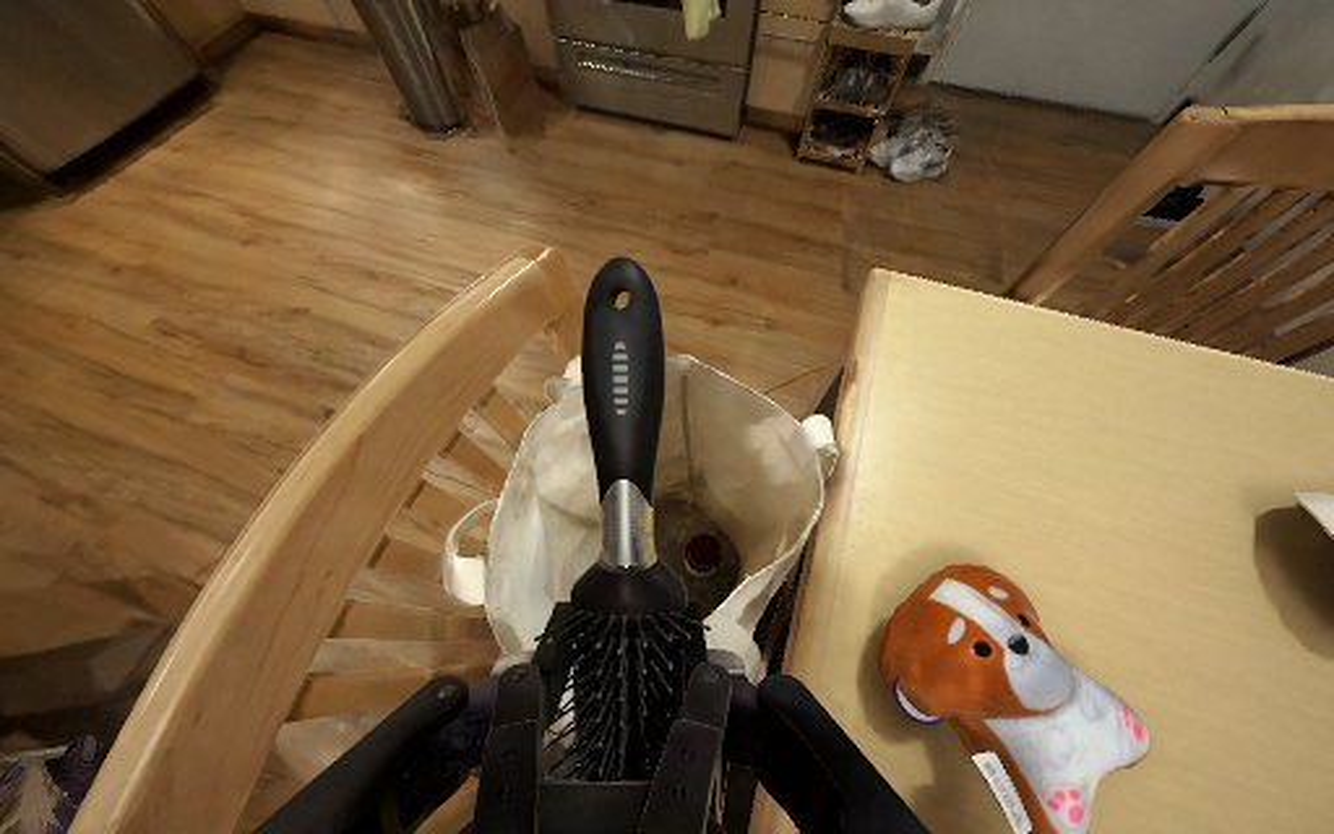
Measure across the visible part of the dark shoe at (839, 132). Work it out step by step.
Actual size ≈ 20.9 cm
Edges: (813, 130), (869, 136)
Size in the image = √((869 − 813)² + (136 − 130)²) = 56 px
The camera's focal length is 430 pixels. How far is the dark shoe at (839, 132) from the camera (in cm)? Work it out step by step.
Distance = focal length × actual size / size in the image = 430 × 20.9 / 56 = 160.5 cm
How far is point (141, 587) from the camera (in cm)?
104.3
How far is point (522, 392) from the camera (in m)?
1.27
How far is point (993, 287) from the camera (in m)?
1.43
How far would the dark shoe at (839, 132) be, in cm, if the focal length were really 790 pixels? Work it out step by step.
Distance = focal length × actual size / size in the image = 790 × 20.9 / 56 = 294.8 cm
